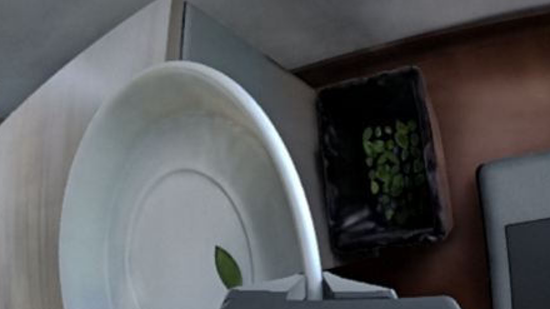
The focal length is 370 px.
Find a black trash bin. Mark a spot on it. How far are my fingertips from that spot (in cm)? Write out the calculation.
Where the fingertips would meet: at (315, 283), depth: about 18.3 cm
Black trash bin: at (366, 217), depth: about 79.0 cm
Ahead = object depth - fingertip depth = 79.0 - 18.3 = 60.7 cm
Right of the fingertips: about 9.8 cm
Down from the fingertips: about 3.0 cm
Total distance = sqrt(ahead^2 + right^2 + down^2) = sqrt(60.7^2 + 9.8^2 + 3.0^2) = 61.6 cm
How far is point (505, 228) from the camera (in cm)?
66.0
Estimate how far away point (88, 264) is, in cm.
31.3
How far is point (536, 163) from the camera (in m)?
0.654
